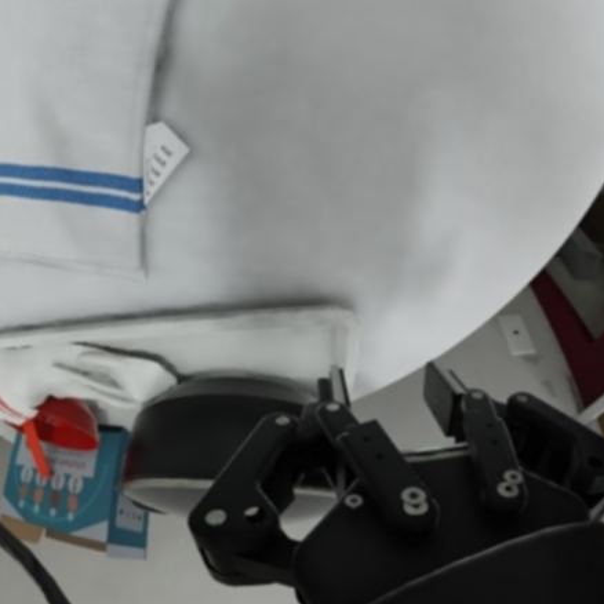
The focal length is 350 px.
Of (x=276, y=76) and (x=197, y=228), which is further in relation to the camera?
(x=197, y=228)

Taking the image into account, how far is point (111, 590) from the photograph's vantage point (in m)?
0.408

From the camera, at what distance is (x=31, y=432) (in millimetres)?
325

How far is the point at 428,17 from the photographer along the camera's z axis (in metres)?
0.109

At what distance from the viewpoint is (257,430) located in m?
0.110

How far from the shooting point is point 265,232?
202 mm

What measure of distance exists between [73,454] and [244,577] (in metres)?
0.472

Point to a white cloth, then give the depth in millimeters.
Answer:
(37,368), 264 millimeters

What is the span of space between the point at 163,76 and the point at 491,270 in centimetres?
23.8

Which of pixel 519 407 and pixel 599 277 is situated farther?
pixel 599 277

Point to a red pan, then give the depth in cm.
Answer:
[82, 426], 32.3 cm

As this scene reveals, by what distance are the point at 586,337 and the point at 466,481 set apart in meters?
0.821

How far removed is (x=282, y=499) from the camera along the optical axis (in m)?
0.091

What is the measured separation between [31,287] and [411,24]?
1.001 feet

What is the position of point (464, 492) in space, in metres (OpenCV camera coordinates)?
(0.044, 0.050, 0.075)

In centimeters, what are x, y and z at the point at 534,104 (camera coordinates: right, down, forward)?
(11.9, -10.8, 13.2)

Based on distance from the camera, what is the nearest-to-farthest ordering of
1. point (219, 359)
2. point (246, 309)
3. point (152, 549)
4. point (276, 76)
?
point (276, 76)
point (246, 309)
point (219, 359)
point (152, 549)

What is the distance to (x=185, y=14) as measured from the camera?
10.7 centimetres

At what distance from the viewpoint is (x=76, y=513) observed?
333 millimetres
